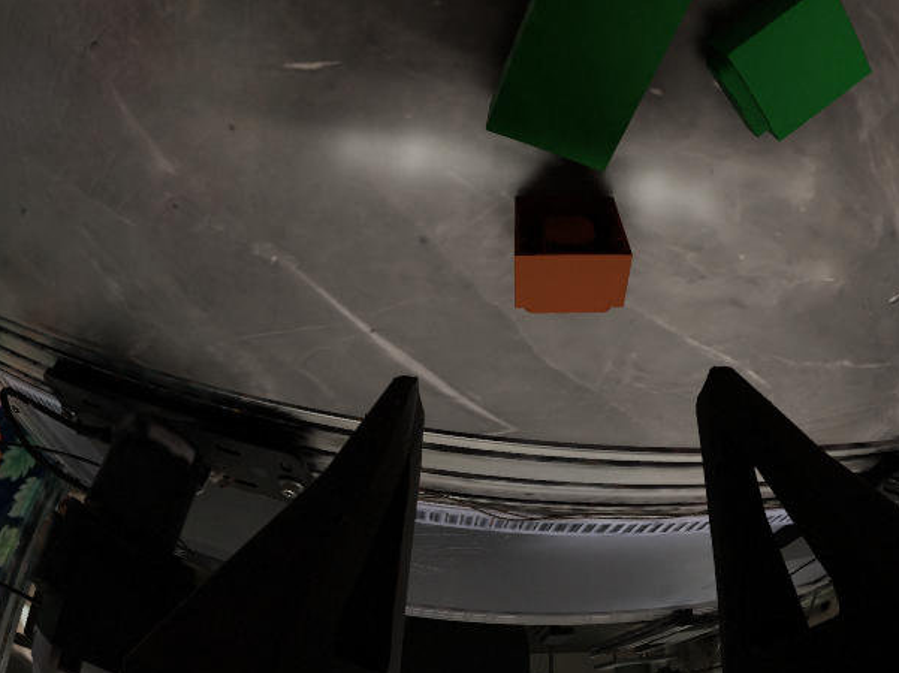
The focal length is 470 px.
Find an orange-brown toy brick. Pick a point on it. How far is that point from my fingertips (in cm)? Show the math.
Where the fingertips would meet: at (568, 397), depth ≈ 9.9 cm
Orange-brown toy brick: at (584, 247), depth ≈ 13.3 cm
Forward = object depth - fingertip depth = 13.3 - 9.9 = 3.4 cm
Right of the fingertips ≈ 0.8 cm
Down from the fingertips ≈ -3.4 cm
Distance = √(forward² + right² + down²) = √(3.4² + 0.8² + (-3.4)²) = 4.9 cm
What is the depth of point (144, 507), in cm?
17.2
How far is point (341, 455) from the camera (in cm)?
6.9
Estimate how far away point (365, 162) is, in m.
0.142
